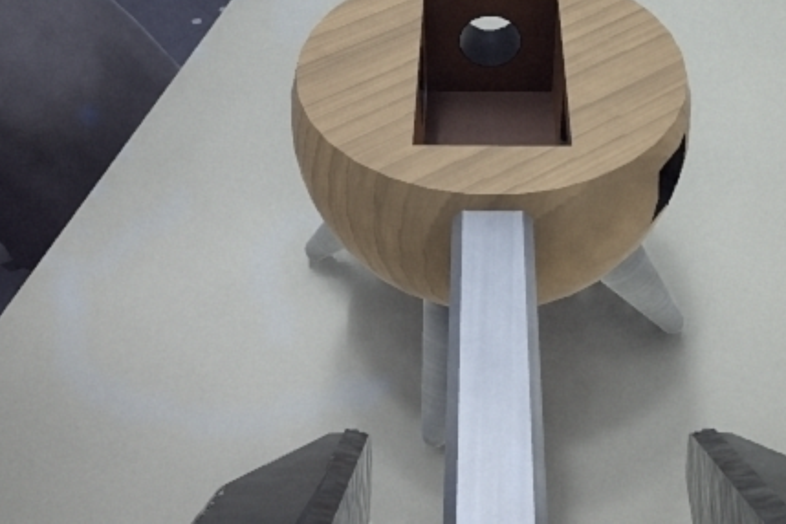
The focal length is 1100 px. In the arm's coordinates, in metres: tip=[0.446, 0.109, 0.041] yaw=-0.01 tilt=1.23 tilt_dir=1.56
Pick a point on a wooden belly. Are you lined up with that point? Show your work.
Wooden belly: pixel (545, 198)
Going straight down, the gripper lands at: (527, 499)
Gap right in the image ≈ 0.002 m
Gap up in the image ≈ 0.029 m
Image right, in the arm's axes = (cos(yaw), sin(yaw)) = (cos(-0.01), sin(-0.01)) = (1.000, -0.010)
Image up, in the arm's axes = (-sin(yaw), cos(yaw)) = (0.010, 1.000)
Move = gap right × image right + gap up × image up = 0.002 × (1.000, -0.010) + 0.029 × (0.010, 1.000) = (0.002, 0.029) m
New position = tip + move = (0.446, 0.109) + (0.002, 0.029) = (0.448, 0.138) m
Distance to move = √(0.002² + 0.029²) = 0.029 m
Lined up (within 0.02 m)? 0.029 ≥ 0.02, so no
